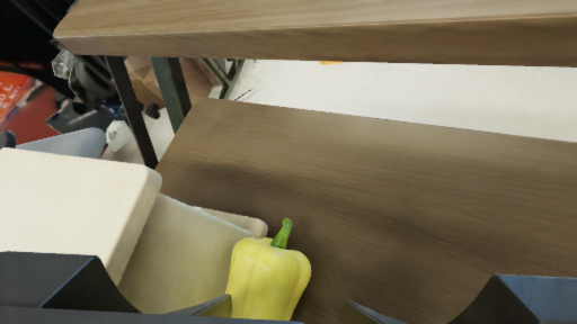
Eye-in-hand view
At what distance from the camera does pixel (x=348, y=191) appear?
A) 0.194 meters B) 0.136 meters C) 0.067 meters D) 0.095 meters
A

Compute the depth of the yellow bell pepper located at (x=259, y=266) in camera coordinates.
A) 0.146 meters B) 0.246 meters
A

Tell me the distance from the viewpoint to pixel (x=503, y=62).
A) 0.126 meters B) 0.074 meters C) 0.215 meters D) 0.368 meters
B

Taking pixel (x=265, y=281) as the reference, how far behind it is pixel (x=423, y=208) in depth?
A) 0.028 meters B) 0.007 meters C) 0.014 meters
A

